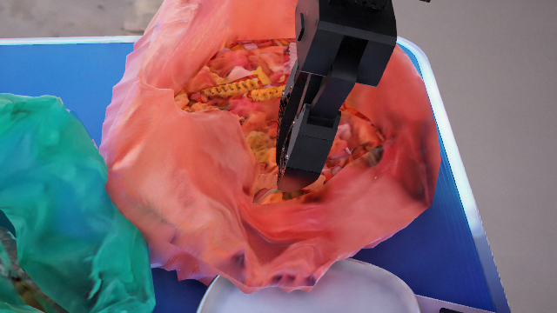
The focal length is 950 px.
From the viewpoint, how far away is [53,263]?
693mm

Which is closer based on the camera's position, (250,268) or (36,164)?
(250,268)

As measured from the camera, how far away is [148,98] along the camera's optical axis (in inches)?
27.49

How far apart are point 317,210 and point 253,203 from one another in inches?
2.57

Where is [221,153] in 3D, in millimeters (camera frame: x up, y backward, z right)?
(2, -683, -41)

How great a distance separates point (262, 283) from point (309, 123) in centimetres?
11.9

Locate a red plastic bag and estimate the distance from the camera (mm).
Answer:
(176, 150), 679 mm

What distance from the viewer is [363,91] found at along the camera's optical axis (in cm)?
81.2

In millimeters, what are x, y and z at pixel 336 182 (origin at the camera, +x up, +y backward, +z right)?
(-20, -739, 45)

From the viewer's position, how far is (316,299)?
0.689 meters

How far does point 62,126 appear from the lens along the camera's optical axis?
0.699m

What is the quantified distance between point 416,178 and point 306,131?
0.143 m

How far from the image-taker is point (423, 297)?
2.340ft

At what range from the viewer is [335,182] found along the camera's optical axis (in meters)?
0.739

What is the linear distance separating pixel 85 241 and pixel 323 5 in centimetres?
24.8

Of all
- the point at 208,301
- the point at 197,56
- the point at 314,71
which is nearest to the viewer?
the point at 314,71

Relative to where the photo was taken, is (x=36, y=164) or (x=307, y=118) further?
(x=36, y=164)

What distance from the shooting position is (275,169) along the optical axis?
77.4cm
